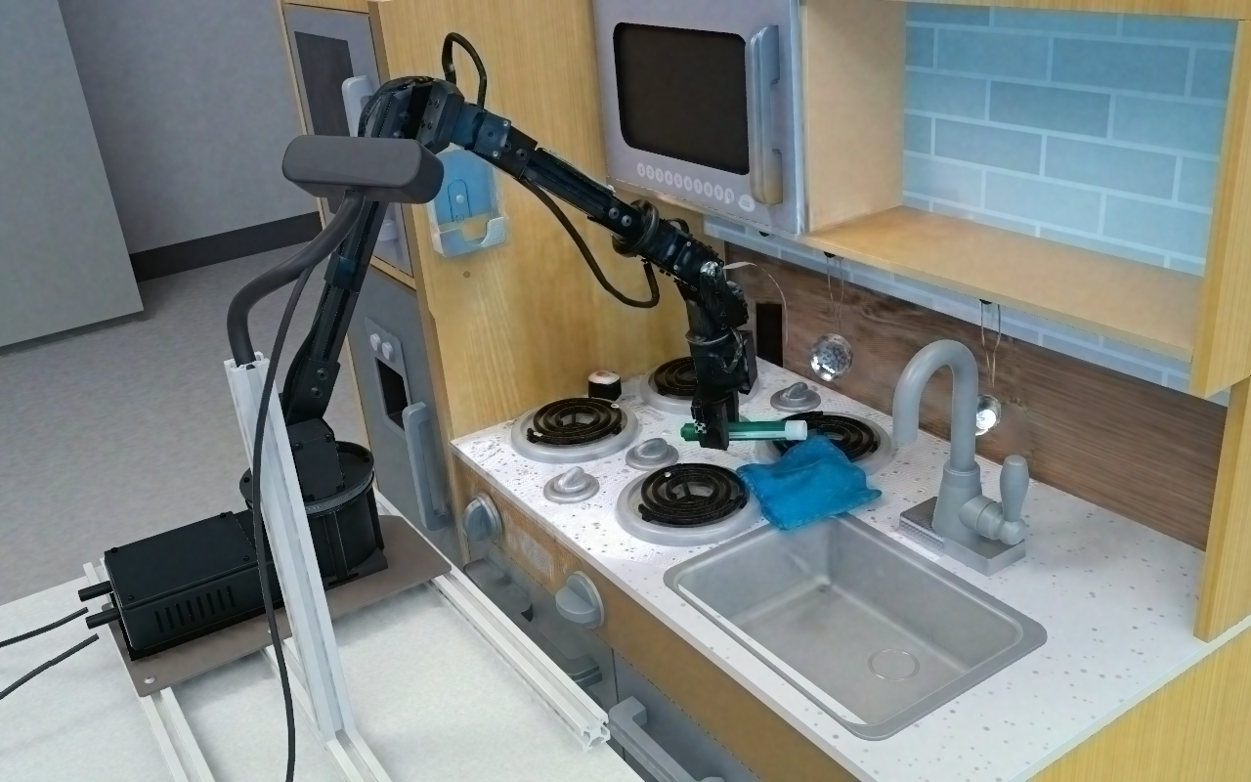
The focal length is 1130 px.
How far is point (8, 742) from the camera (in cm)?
75.5
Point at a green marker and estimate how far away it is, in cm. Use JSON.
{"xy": [787, 428], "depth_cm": 101.5}
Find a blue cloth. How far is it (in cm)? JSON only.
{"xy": [791, 492], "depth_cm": 102.8}
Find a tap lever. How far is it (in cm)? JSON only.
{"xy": [1014, 471], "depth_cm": 87.5}
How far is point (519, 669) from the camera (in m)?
0.753
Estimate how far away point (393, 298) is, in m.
1.237
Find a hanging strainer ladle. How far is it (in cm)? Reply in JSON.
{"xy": [826, 377], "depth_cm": 117.6}
